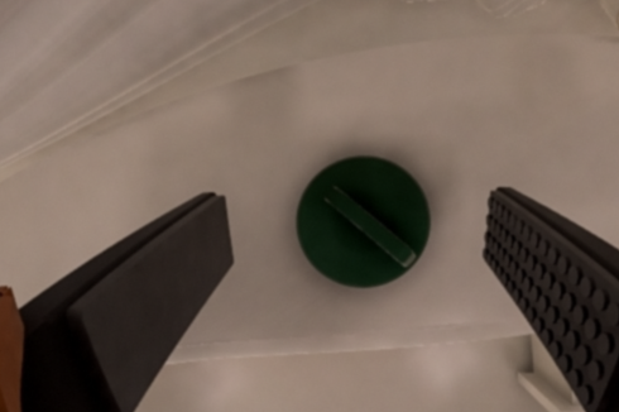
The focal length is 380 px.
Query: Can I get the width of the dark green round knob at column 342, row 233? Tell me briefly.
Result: About 2.1 inches across.
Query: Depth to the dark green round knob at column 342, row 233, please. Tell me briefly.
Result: It's about 5.8 inches away.
